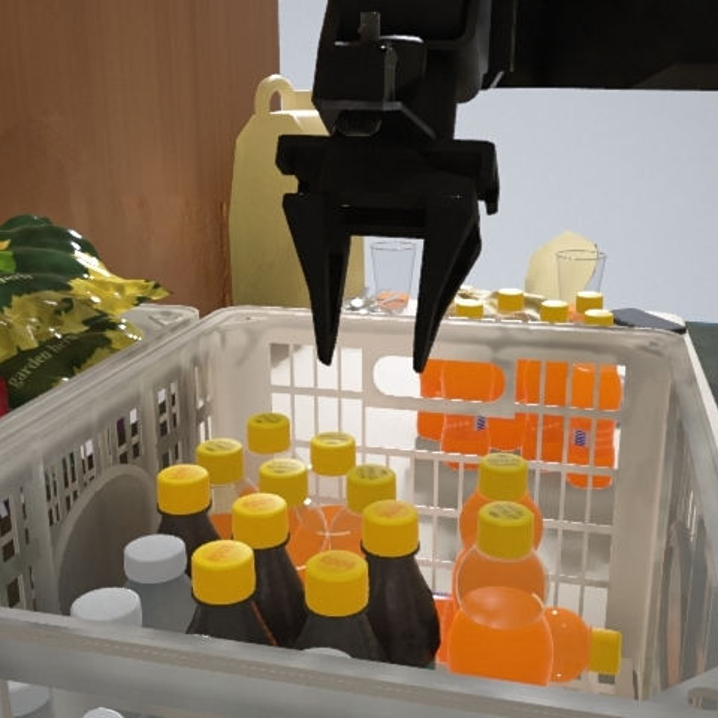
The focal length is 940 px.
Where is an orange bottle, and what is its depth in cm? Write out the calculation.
Position in the image: (486, 627)
Edge pixels: (459, 603), (544, 615)
Apparent span = sqrt((544 - 459)^2 + (615 - 603)^2) = 86 px
Actual span: about 4.3 cm
Depth = focal length * actual span / apparent span = 940 * 4.3 / 86 = 47.0 cm
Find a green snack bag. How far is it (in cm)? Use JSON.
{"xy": [44, 284], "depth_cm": 57.2}
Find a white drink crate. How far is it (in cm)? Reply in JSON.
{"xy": [705, 630], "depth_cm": 35.6}
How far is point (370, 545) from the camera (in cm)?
46.1
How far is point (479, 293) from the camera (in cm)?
171.6
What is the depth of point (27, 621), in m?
0.27
